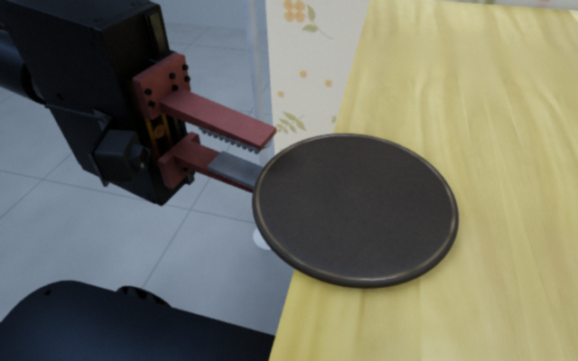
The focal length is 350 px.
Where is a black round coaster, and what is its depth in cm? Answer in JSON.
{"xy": [399, 199], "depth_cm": 18.8}
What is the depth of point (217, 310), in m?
0.919
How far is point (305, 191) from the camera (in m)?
0.193
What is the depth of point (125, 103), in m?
0.204
